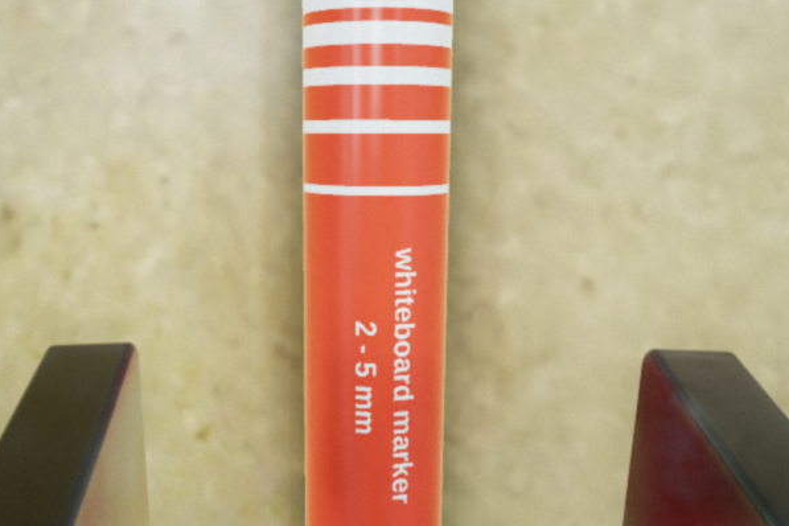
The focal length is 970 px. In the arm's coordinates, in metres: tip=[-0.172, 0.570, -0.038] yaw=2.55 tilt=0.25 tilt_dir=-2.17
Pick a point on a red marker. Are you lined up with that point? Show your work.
Red marker: at (349, 308)
Going straight down, the gripper lands at: (367, 362)
Error right in the picture ≈ -0.002 m
Error up in the picture ≈ 0.007 m
Picture right, in the arm's axes = (cos(yaw), sin(yaw)) = (cos(2.55), sin(2.55)) = (-0.830, 0.558)
Picture up, in the arm's axes = (-sin(yaw), cos(yaw)) = (-0.558, -0.830)
Move = error right × picture right + error up × picture up = -0.002 × (-0.830, 0.558) + 0.007 × (-0.558, -0.830) = (-0.002, -0.007) m
Target = tip + move = (-0.172, 0.570) + (-0.002, -0.007) = (-0.174, 0.563) m
Distance to move = √((-0.002)² + (-0.007)²) = 0.007 m
Lined up (within 0.02 m)? 0.007 < 0.02, so yes
